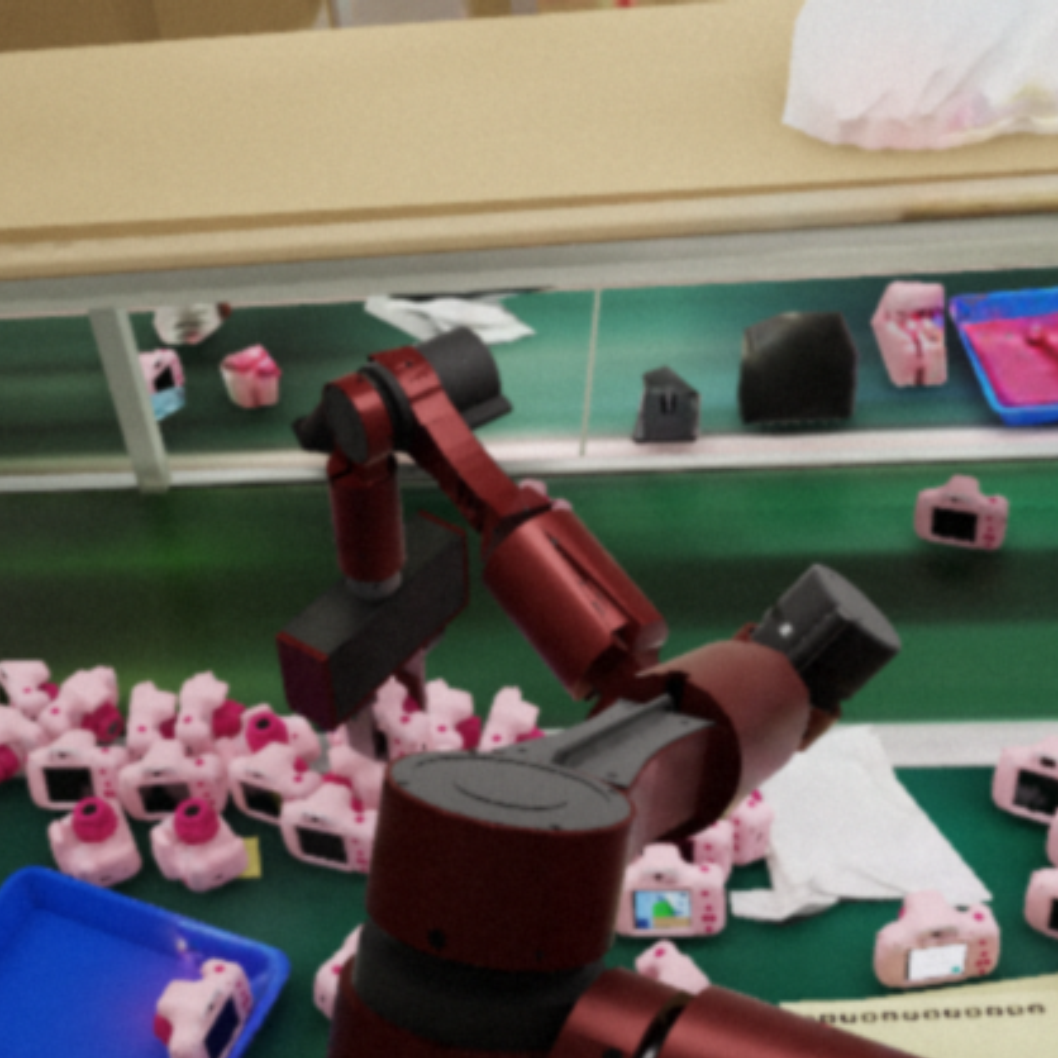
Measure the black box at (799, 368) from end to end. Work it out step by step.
Physical size ≈ 12.5 cm
Edges: (739, 368), (858, 368)
Size in the image = 858 - 739 = 119 px
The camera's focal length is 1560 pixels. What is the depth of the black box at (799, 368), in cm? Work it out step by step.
Distance = focal length · physical size / size in the image = 1560 · 12.5 / 119 = 163.9 cm
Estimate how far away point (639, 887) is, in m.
1.12
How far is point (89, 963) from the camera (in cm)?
118.1
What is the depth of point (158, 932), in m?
1.18
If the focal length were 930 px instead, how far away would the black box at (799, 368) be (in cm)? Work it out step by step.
Distance = focal length · physical size / size in the image = 930 · 12.5 / 119 = 97.7 cm
